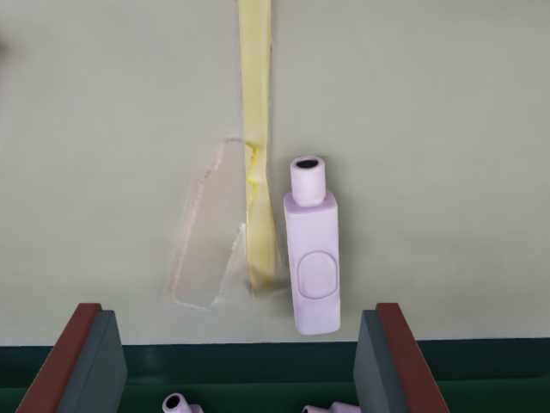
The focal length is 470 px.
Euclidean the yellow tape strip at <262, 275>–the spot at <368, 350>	6.4 centimetres
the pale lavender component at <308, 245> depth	12.9 centimetres
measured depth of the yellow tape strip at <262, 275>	15.0 centimetres
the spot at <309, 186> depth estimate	12.2 centimetres
